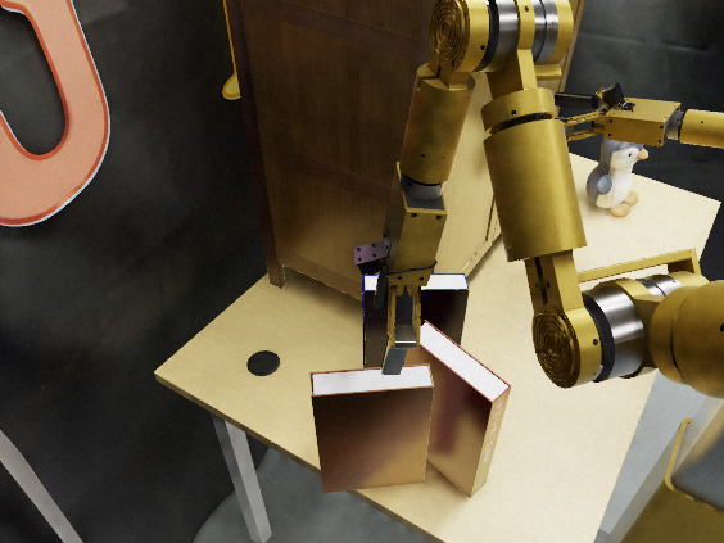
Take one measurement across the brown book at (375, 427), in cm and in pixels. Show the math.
Actual span ≈ 15.7 cm
Opposite edges: (315, 432), (429, 424)
Span in the image = √((429 - 315)² + (432 - 424)²) = 114 px
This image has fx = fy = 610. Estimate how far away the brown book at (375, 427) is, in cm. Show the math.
Depth = focal length · actual span / span in the image = 610 · 15.7 / 114 = 84.0 cm
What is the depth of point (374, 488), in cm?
95.3
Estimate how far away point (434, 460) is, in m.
0.974
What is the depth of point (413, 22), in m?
0.742
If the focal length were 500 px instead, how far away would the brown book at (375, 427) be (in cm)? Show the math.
Depth = focal length · actual span / span in the image = 500 · 15.7 / 114 = 68.9 cm
